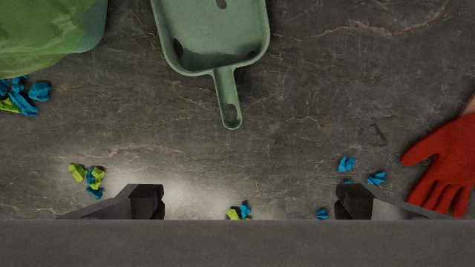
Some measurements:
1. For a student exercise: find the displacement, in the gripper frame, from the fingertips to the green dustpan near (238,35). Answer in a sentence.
Expressed in the hand's own frame, the displacement to the green dustpan is 0.4 cm left, 10.0 cm up and 29.3 cm forward.
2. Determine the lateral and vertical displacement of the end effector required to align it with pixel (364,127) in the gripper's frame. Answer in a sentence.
To center pixel (364,127) on the tool axis, the gripper moves 18.4 cm right and 3.0 cm down.
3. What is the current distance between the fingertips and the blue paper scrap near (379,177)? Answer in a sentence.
Measured from the fingertips, the blue paper scrap near (379,177) is 38.0 cm away.
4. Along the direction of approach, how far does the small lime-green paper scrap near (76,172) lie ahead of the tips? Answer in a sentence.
Only counting the approach direction, the small lime-green paper scrap near (76,172) is forward of the fingertip plane by 28.7 cm.
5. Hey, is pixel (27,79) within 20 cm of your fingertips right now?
no
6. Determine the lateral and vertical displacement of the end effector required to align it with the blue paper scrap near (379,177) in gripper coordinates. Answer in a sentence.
To line the gripper up with the blue paper scrap near (379,177) in its own frame, it should move 21.2 cm right and 10.6 cm down.
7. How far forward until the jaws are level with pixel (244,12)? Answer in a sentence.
The remaining forward travel before the fingers are even with pixel (244,12) is 29.2 cm.
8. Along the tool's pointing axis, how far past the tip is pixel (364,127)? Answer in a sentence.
The gripper's remaining advance to be level with pixel (364,127) is 30.3 cm.
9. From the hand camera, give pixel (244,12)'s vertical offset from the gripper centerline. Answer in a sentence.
The up/down offset of pixel (244,12) from the tool axis, in the end effector's frame, is 12.8 cm up.
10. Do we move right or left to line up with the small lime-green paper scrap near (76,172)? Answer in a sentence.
With the gripper as reference, the small lime-green paper scrap near (76,172) sits to the left.
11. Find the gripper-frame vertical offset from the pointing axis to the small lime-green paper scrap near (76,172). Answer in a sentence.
The up/down move of the end effector in its own frame that lines it up with the small lime-green paper scrap near (76,172) is 9.4 cm down.
